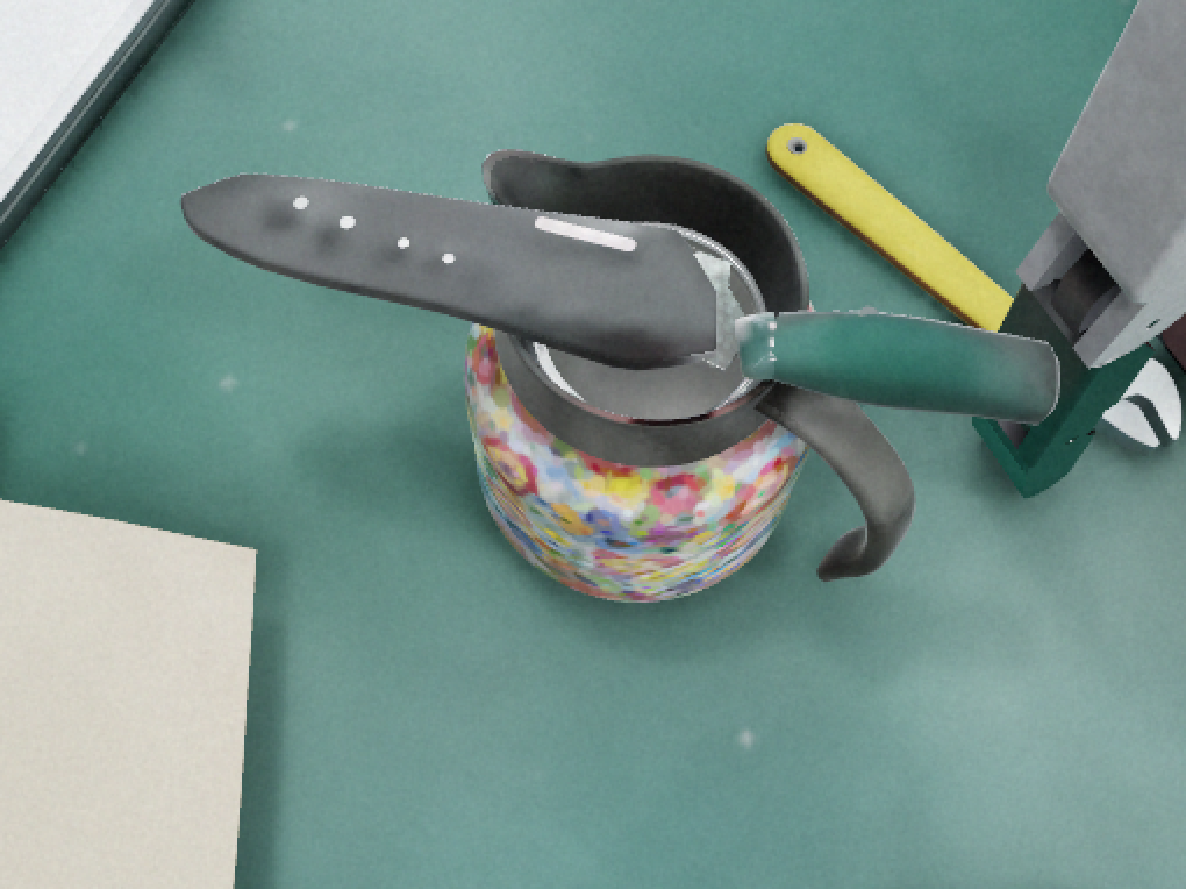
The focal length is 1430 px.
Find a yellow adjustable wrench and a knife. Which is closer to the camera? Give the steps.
Yellow adjustable wrench: at (956, 292), depth ≈ 56.7 cm
Knife: at (591, 282), depth ≈ 40.7 cm
Comparison: 40.7 < 56.7
Answer: knife
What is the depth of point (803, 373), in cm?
39.0
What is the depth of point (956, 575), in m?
0.52
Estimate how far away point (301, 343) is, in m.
0.55
